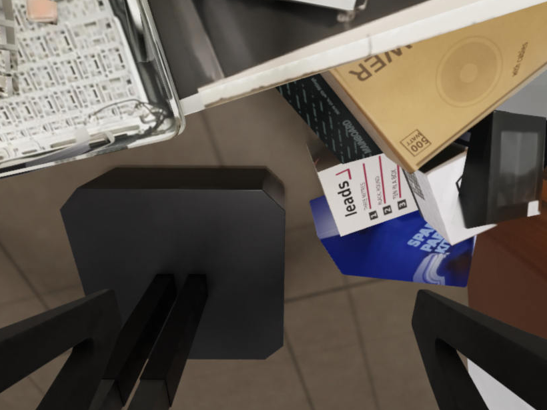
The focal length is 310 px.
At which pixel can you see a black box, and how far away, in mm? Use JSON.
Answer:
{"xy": [505, 143], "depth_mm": 505}

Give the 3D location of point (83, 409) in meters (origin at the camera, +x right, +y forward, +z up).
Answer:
(-0.050, 0.082, -0.054)

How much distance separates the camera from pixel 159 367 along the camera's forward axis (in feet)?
2.019

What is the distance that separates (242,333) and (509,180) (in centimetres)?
82.8

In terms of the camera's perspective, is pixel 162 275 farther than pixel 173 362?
Yes

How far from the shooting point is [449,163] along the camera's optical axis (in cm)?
54.2

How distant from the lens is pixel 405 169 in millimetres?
433

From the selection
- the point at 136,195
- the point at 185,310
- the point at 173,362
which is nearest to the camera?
the point at 173,362

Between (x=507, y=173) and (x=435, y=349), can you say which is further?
(x=507, y=173)

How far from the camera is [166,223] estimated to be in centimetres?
85.9

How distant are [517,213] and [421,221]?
28.6 cm

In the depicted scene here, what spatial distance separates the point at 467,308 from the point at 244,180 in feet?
2.725

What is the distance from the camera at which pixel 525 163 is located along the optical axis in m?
0.526

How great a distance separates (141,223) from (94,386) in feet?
2.732

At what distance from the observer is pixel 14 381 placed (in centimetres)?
6.2

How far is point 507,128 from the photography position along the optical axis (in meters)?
0.500

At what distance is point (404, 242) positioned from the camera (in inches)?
33.59

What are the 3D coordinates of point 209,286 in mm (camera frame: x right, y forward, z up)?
(-190, 933, -245)
